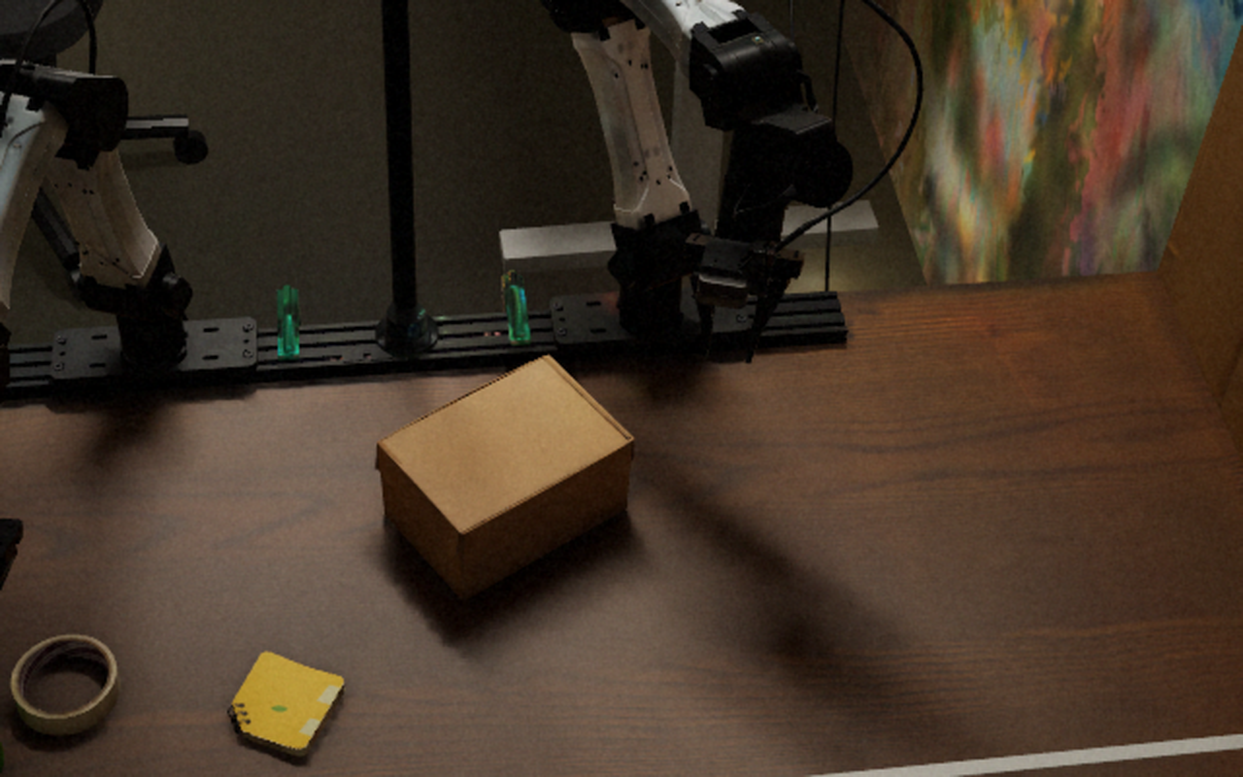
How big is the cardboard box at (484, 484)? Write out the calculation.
Physical span ≈ 22.2 cm
Opposite edges: (401, 532), (609, 413)
Span in the image = √((609 − 401)² + (532 − 413)²) = 240 px
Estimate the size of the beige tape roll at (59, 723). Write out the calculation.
Physical span ≈ 8.7 cm
Opposite edges: (15, 701), (116, 667)
Span in the image = √((116 − 15)² + (701 − 667)²) = 107 px
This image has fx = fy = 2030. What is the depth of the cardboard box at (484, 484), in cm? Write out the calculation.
Depth = focal length × physical span / span in the image = 2030 × 22.2 / 240 = 187.8 cm
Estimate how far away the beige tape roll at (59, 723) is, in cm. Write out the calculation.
Depth = focal length × physical span / span in the image = 2030 × 8.7 / 107 = 165.1 cm
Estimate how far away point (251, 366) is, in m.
2.008
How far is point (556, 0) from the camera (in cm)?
189.5
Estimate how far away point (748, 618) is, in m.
1.843
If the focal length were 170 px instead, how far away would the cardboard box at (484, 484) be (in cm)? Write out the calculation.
Depth = focal length × physical span / span in the image = 170 × 22.2 / 240 = 15.7 cm
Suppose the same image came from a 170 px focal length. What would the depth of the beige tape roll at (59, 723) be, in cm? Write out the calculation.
Depth = focal length × physical span / span in the image = 170 × 8.7 / 107 = 13.8 cm
